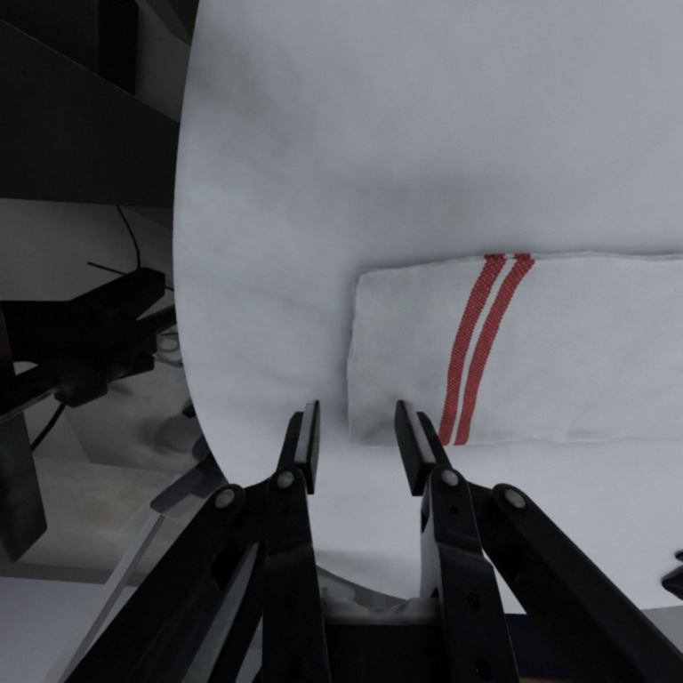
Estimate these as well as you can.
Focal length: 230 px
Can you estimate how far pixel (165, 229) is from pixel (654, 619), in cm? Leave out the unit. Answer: 191.4
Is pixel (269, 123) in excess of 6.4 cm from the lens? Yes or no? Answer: yes
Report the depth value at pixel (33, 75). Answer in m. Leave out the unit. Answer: 0.122
